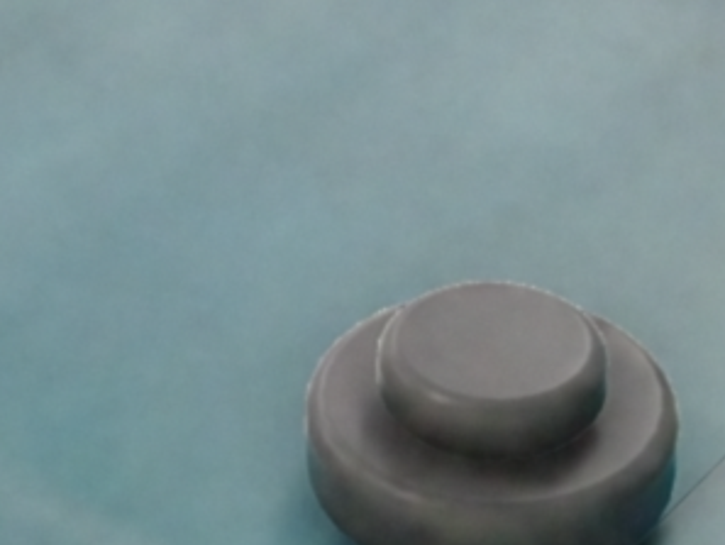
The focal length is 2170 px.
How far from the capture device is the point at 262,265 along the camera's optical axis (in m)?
0.31

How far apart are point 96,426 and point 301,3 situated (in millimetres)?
118

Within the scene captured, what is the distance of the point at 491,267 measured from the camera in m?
0.31

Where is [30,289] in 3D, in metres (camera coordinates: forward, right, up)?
(0.308, -0.047, -0.002)

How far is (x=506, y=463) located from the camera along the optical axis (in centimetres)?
25.7

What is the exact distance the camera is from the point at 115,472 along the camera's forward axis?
0.28m

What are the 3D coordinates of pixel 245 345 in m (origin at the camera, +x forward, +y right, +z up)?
(0.297, -0.016, -0.010)

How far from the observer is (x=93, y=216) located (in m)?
0.32

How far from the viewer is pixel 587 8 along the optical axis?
0.38 meters

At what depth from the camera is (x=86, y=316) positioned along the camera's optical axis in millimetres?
303

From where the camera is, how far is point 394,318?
0.27 meters

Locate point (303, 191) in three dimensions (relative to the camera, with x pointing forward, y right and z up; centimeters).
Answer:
(32.8, -0.9, 1.2)

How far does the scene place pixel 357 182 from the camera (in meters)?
0.33

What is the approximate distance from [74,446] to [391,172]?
7.7 cm
